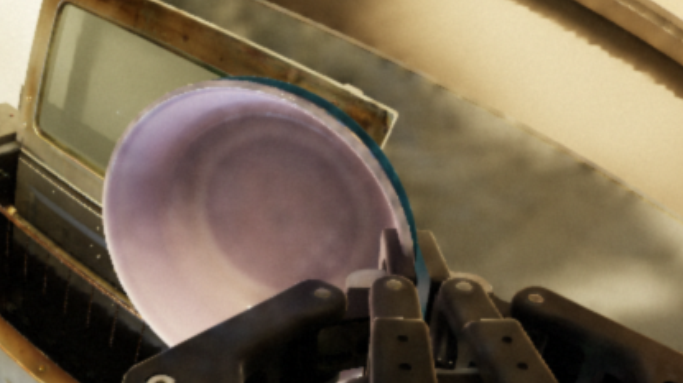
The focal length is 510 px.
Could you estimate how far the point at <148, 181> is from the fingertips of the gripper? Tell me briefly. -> roughly 10.1 centimetres
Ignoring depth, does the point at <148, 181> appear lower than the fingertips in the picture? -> no
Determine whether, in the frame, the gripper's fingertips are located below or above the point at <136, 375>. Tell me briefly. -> The gripper's fingertips appear above the point at <136, 375> in the frame.
